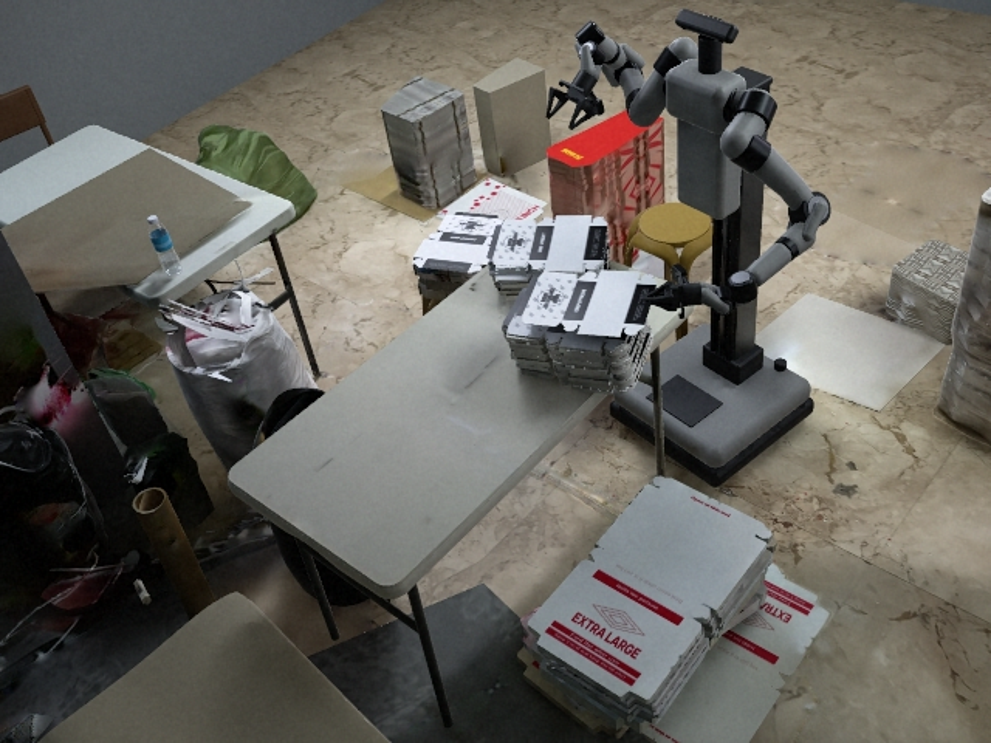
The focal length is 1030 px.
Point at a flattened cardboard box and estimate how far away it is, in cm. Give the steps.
Position in the image: (601, 310)
Opposite edges: (522, 299), (650, 305)
Span in pixels = √((650 − 522)² + (305 − 299)²) = 128 px
Real span ≈ 32.6 cm
Depth = focal length × real span ÷ span in pixels = 1030 × 32.6 ÷ 128 = 262.3 cm
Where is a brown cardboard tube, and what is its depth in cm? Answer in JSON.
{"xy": [161, 519], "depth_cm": 282.1}
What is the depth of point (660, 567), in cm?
268.6
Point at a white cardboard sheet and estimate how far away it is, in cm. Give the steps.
Position in the image: (877, 364)
Opposite edges: (768, 326), (914, 377)
Span in pixels = √((914 − 768)² + (377 − 326)²) = 155 px
Real span ≈ 54.3 cm
Depth = focal length × real span ÷ span in pixels = 1030 × 54.3 ÷ 155 = 360.8 cm
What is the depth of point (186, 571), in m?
2.980
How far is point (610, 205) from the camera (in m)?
3.912
